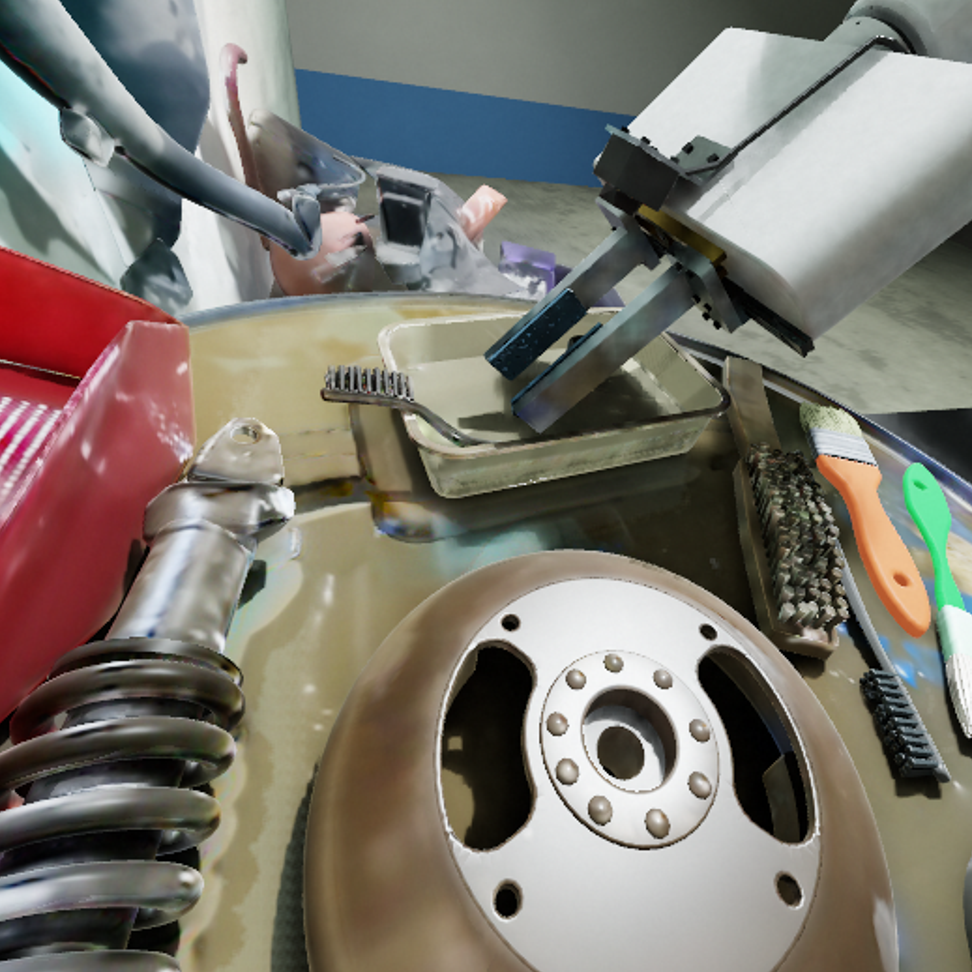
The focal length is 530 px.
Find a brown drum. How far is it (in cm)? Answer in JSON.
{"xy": [706, 916], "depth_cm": 11.5}
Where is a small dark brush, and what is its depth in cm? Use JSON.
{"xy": [377, 390], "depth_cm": 22.8}
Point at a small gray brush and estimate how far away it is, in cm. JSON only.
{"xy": [909, 742], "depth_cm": 18.3}
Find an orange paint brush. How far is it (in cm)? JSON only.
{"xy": [834, 448], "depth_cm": 31.7}
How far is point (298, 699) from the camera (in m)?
0.174
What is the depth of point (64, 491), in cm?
15.4
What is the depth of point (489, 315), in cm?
32.0
